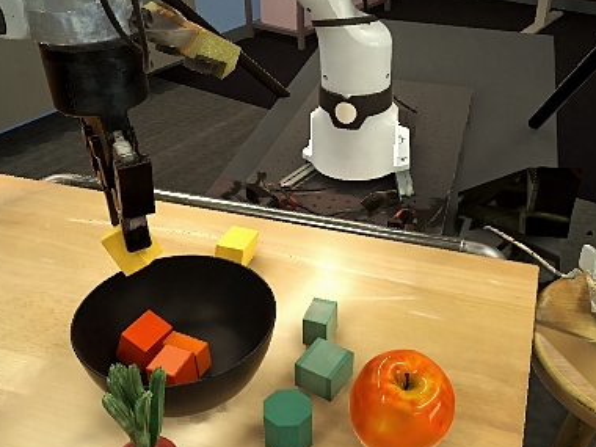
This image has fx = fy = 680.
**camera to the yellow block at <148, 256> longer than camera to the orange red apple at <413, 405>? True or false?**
true

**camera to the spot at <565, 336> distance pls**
about 74.4cm

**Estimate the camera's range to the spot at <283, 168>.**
about 118.7cm

